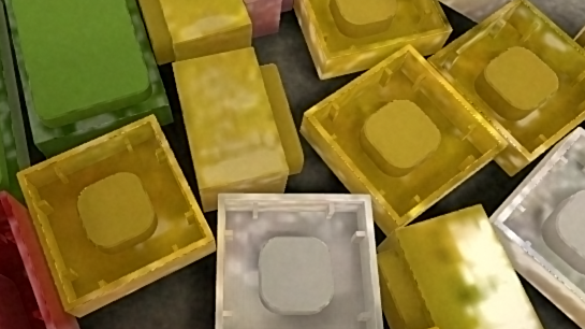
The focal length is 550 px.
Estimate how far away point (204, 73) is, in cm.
12.5
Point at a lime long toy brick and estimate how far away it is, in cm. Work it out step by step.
Position in the image: (66, 71)
Edges: (15, 48), (139, 12)
Span in pixels = sqrt((139 - 15)^2 + (48 - 12)^2) = 129 px
True span ≈ 3.2 cm
Distance from the camera = focal length * true span / span in pixels = 550 * 3.2 / 129 = 13.6 cm
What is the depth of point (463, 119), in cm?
12.7
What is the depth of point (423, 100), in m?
0.134
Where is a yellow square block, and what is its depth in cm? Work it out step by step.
Position in the image: (527, 96)
Edges: (480, 22), (567, 133)
Span in pixels = sqrt((567 - 480)^2 + (133 - 22)^2) = 141 px
True span ≈ 3.2 cm
Distance from the camera = focal length * true span / span in pixels = 550 * 3.2 / 141 = 12.5 cm
